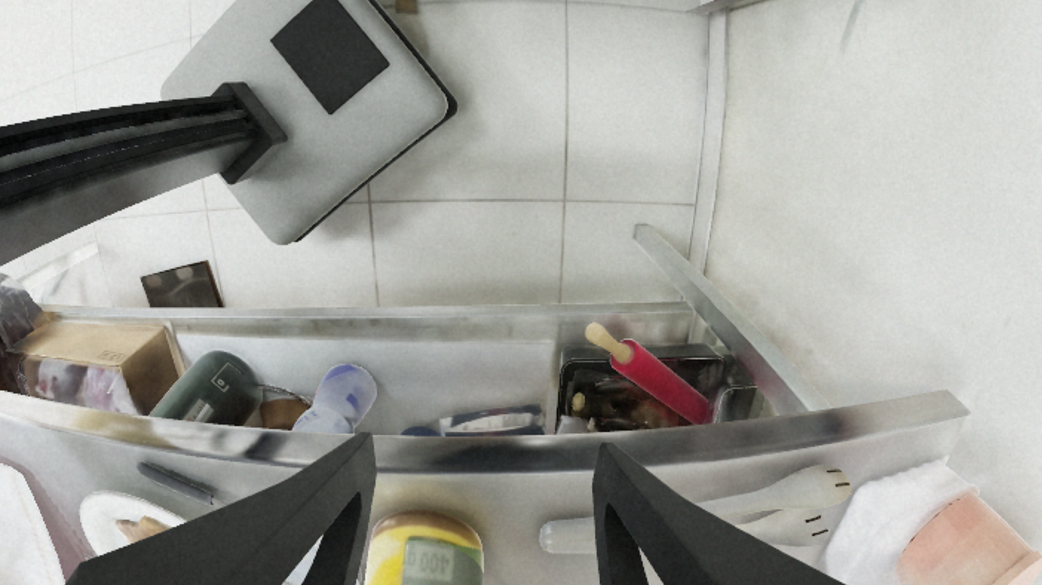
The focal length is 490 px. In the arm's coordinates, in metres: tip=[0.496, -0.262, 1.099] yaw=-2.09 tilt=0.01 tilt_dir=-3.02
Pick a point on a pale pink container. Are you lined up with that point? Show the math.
Pale pink container: at (943, 529)
Where the gripper would land: (496, 131)
Gap right in the image ≈ 0.369 m
Gap up in the image ≈ -0.174 m
Image right, in the arm's axes = (cos(yaw), sin(yaw)) = (cos(-2.09), sin(-2.09)) = (-0.496, -0.868)
Image up, in the arm's axes = (-sin(yaw), cos(yaw)) = (0.868, -0.496)
Move = gap right × image right + gap up × image up = 0.369 × (-0.496, -0.868) + (-0.174) × (0.868, -0.496) = (-0.334, -0.234) m
Target = tip + move = (0.496, -0.262) + (-0.334, -0.234) = (0.162, -0.496) m
Distance to move = √((-0.334)² + (-0.234)²) = 0.408 m
Lined up (within 0.02 m)? 0.408 ≥ 0.02, so no
